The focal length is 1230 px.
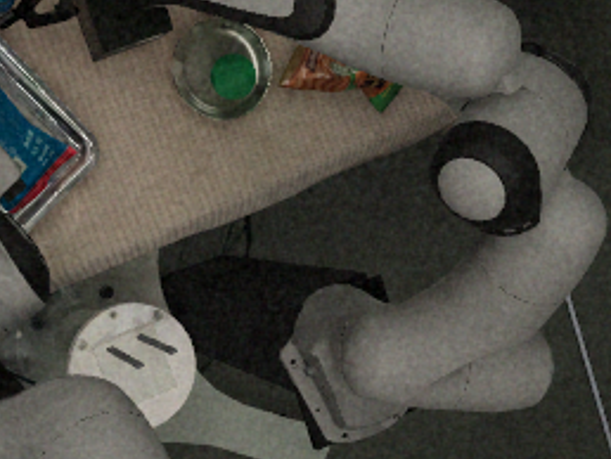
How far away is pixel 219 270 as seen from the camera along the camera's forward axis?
2231mm

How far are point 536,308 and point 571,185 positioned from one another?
0.134 m

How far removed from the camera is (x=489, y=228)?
1169 millimetres

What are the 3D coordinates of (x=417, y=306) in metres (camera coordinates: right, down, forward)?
(0.123, 0.085, 1.354)

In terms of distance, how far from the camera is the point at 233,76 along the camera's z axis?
5.316 feet

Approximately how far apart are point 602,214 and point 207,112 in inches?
24.87

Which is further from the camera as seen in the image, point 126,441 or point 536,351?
point 536,351

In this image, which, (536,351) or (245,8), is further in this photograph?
(536,351)

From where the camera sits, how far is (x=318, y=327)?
165.6cm

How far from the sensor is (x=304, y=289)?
5.814 ft

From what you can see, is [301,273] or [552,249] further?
[301,273]

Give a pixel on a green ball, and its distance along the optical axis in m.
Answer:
(233,69), 1.621 m

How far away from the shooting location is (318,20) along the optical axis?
3.793 ft

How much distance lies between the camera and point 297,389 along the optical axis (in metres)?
1.713

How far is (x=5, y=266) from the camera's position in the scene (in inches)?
45.03

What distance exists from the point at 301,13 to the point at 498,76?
0.631ft

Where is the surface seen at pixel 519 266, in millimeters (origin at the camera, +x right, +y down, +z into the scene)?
(212, 37, 1227)

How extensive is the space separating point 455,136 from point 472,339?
0.265 metres
